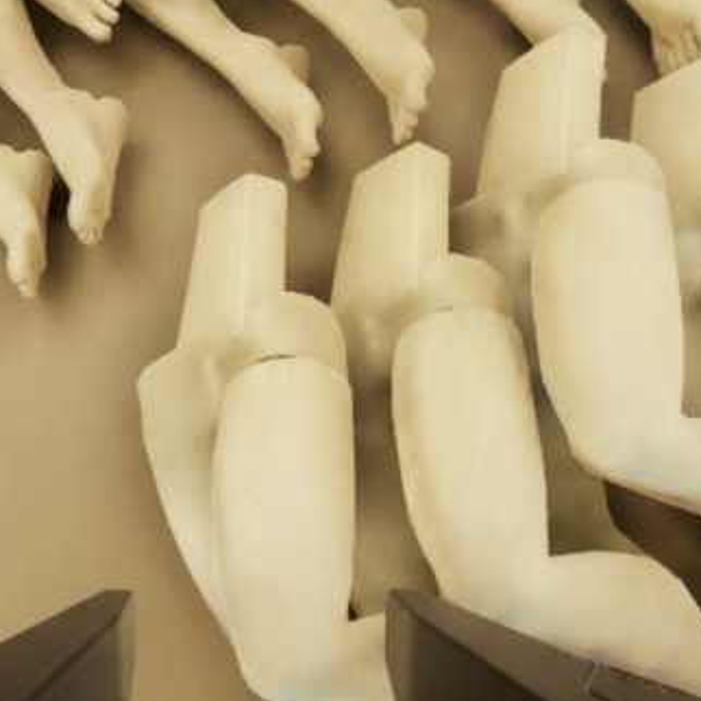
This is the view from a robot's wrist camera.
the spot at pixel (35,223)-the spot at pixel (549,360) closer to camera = the spot at pixel (549,360)
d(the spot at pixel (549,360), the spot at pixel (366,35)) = 92 millimetres
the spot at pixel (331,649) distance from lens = 109 millimetres
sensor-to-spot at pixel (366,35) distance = 183 millimetres
